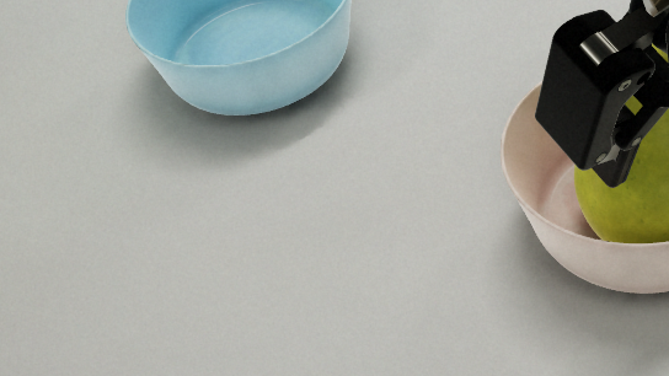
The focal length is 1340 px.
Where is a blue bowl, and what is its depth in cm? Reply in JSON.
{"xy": [276, 32], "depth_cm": 72.7}
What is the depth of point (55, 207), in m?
0.655
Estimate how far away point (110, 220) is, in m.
0.642
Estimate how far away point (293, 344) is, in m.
0.570
